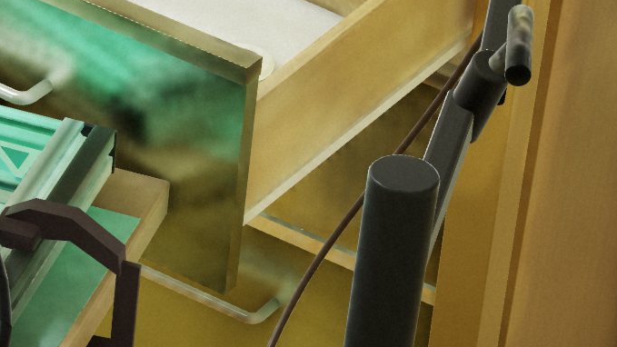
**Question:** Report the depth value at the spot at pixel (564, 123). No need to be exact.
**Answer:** That's 246cm.

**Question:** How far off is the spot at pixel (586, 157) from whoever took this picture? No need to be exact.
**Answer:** Maybe 254cm.

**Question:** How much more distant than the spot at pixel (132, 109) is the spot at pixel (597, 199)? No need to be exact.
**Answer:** 54cm behind.

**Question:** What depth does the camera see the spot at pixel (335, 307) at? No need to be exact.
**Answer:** Roughly 256cm.

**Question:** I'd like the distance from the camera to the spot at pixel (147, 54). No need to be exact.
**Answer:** It's about 204cm away.

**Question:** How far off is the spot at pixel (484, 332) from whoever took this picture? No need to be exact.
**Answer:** Close to 248cm.

